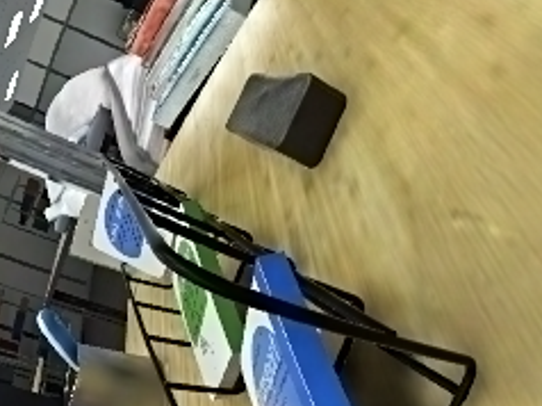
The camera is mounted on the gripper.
- From the viewpoint of this shot, is the silver metal pitcher at pixel (115, 379) under 21 centimetres away? True or false?
- False
- Find which of the black wire holder at pixel (340, 309) and pixel (365, 363) lies farther from the camera.
- My answer is pixel (365, 363).
- is pixel (388, 331) more distant from the lens than pixel (511, 281)
True or false?
- False
- For this image, determine the depth of pixel (288, 277).
- Estimated at 15 centimetres.
- Can you tell how far pixel (89, 213) is from the camera?
- Maybe 61 centimetres.
- the camera and pixel (463, 254) less than 39 centimetres apart? True or false?
- True
